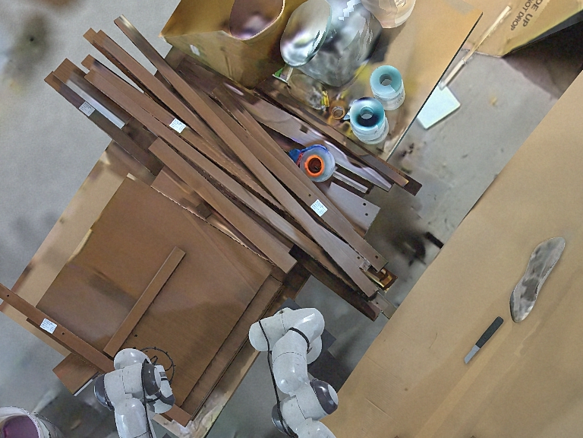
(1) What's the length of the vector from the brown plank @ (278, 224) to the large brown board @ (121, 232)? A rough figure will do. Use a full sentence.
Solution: distance from the brown plank @ (278, 224) to the large brown board @ (121, 232) is roughly 2 ft
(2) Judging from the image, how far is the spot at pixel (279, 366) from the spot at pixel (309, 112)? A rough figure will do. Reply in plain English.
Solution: Straight-line distance, the spot at pixel (279, 366) to the spot at pixel (309, 112): 5 ft.
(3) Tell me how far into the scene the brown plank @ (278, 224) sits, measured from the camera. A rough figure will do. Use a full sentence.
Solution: The camera depth at the brown plank @ (278, 224) is 15 ft.
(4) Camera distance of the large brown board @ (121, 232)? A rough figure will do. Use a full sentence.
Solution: From the lens, the large brown board @ (121, 232) is about 15 ft away.
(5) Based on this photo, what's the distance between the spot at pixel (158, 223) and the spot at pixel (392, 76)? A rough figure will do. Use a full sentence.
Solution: The spot at pixel (392, 76) lies at a distance from the spot at pixel (158, 223) of about 4 ft.
